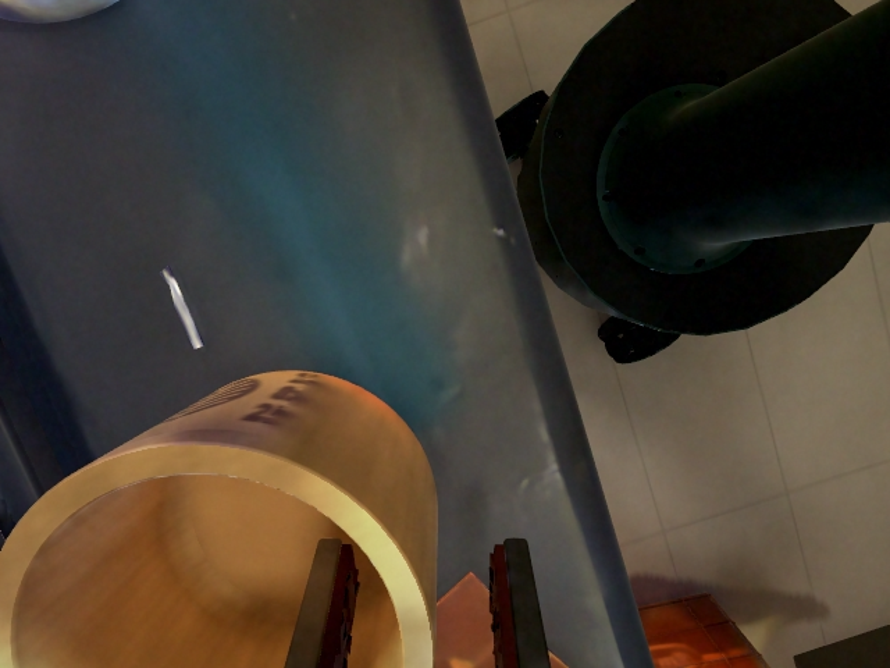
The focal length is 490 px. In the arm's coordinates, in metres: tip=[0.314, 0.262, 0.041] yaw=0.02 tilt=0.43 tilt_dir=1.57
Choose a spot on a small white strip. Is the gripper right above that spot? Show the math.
Small white strip: at (185, 317)
Spot straight below the gripper: (428, 486)
Error right in the image ≈ -0.072 m
Error up in the image ≈ 0.053 m
Image right, in the arm's axes = (cos(yaw), sin(yaw)) = (cos(0.02), sin(0.02)) = (1.000, 0.020)
Image up, in the arm's axes = (-sin(yaw), cos(yaw)) = (-0.020, 1.000)
Move = error right × image right + error up × image up = -0.072 × (1.000, 0.020) + 0.053 × (-0.020, 1.000) = (-0.073, 0.052) m
Goal = tip + move = (0.314, 0.262) + (-0.073, 0.052) = (0.241, 0.314) m
Distance to move = √((-0.073)² + 0.052²) = 0.090 m
Lined up (within 0.02 m)? 0.090 ≥ 0.02, so no
